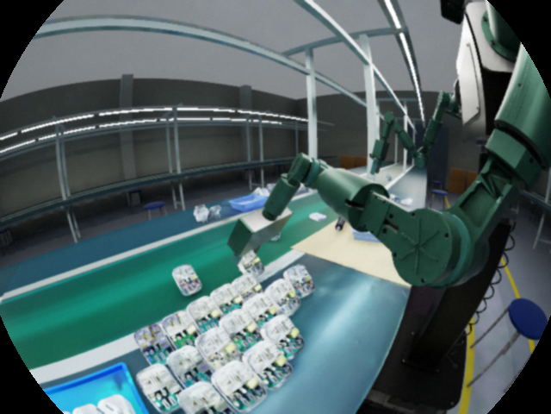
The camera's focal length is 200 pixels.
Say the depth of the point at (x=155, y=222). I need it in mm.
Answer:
1013
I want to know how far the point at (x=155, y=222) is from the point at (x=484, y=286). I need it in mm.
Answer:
1440
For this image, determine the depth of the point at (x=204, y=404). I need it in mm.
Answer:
174
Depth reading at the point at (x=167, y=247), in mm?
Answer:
745
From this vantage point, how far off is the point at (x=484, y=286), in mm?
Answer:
316
